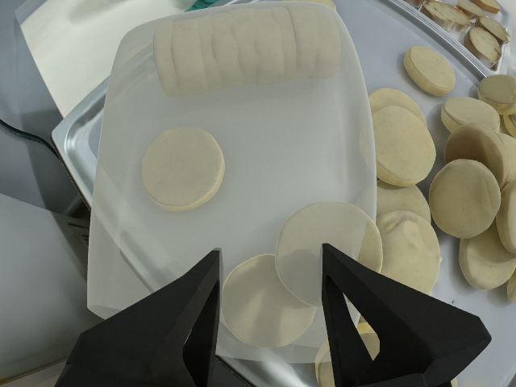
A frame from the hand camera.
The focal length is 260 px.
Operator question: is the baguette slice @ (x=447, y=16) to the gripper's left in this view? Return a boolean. False
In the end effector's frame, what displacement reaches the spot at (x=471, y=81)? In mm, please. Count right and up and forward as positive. (215, 98, 127)
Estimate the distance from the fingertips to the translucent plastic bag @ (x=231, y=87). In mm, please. 80
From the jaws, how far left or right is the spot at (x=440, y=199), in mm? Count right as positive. 111
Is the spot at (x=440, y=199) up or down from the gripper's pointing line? up
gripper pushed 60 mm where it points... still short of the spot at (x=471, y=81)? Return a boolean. True
